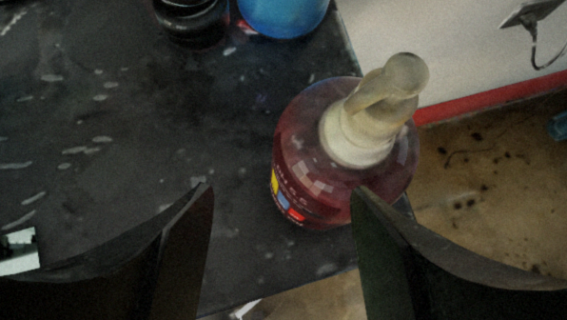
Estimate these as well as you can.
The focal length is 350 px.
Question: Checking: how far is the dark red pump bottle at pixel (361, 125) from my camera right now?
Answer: 17.3 centimeters.

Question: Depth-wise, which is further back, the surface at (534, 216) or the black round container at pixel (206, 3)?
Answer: The surface at (534, 216).

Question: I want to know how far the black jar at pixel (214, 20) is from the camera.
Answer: 36.1 centimeters.

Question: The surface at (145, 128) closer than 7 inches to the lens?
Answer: No.

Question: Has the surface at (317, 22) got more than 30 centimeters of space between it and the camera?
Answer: Yes.

